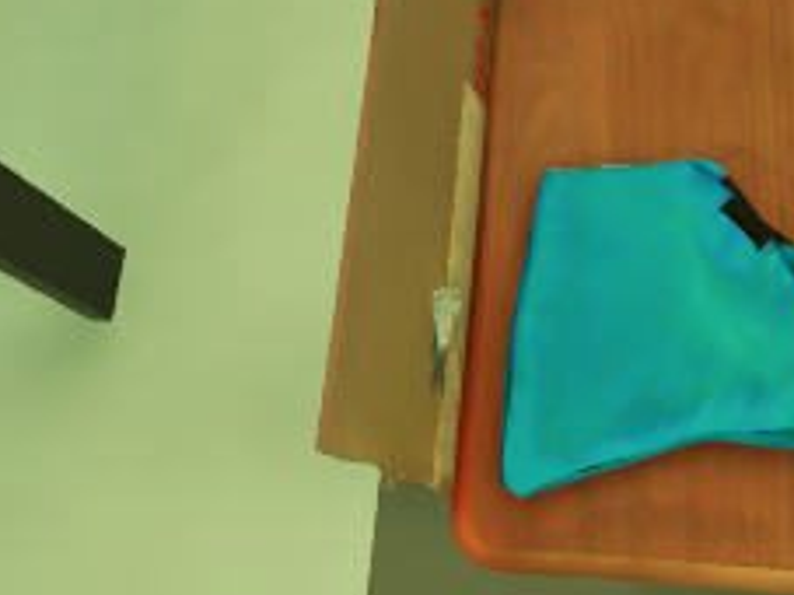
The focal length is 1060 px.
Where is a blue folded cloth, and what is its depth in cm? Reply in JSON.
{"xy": [659, 271], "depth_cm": 54.4}
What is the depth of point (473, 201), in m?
0.594
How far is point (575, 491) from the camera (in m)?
0.522
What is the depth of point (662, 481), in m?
0.520
